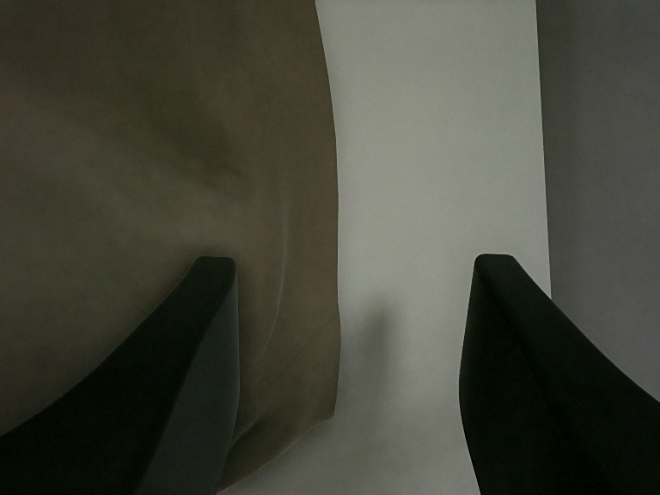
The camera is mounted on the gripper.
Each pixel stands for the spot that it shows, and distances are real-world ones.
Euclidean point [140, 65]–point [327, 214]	4.6 centimetres.
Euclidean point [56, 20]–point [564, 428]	7.6 centimetres.
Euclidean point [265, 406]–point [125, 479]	7.3 centimetres.
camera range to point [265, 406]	14.0 centimetres.
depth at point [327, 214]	14.7 centimetres.
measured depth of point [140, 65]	11.2 centimetres.
